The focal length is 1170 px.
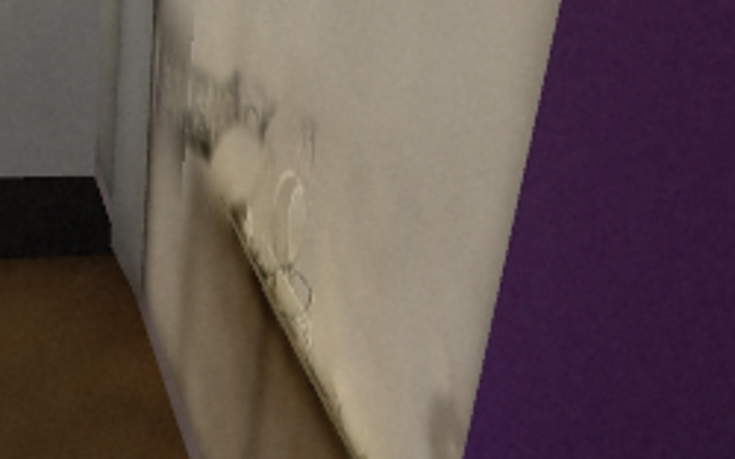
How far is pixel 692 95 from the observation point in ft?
4.112

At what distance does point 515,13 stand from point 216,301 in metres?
1.906

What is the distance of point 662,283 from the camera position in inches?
51.90

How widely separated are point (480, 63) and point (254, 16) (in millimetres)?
1248

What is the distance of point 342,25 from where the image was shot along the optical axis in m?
2.286

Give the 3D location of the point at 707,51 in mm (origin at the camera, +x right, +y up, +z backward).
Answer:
(362, 190, -1226)

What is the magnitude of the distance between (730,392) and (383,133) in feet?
3.351

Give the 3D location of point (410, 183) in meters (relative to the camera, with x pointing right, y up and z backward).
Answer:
(0.074, 0.078, -2.002)

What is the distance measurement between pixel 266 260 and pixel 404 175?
0.901m

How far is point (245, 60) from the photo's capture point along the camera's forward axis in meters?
2.958

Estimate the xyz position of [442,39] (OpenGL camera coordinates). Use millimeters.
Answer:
(120, 302, -1856)

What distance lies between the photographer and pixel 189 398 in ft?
12.232

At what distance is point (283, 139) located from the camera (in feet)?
8.792

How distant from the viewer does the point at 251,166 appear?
2.945 meters

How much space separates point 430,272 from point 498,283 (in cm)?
24.4

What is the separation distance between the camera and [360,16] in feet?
7.200

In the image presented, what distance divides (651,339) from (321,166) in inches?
47.19

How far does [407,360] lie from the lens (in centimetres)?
204.5
